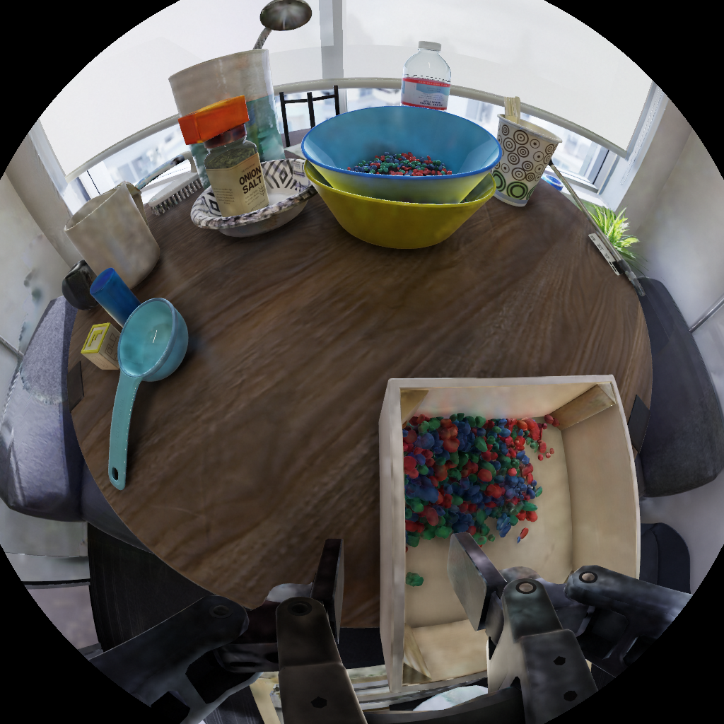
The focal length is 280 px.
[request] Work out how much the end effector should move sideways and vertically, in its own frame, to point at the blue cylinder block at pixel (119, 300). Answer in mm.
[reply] left by 214, up by 135
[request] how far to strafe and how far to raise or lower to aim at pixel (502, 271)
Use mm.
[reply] right by 118, up by 175
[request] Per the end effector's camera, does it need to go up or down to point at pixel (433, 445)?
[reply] up
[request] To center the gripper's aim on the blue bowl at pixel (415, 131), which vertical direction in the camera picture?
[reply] up
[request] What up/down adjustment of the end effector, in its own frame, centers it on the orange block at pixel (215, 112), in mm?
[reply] up by 292
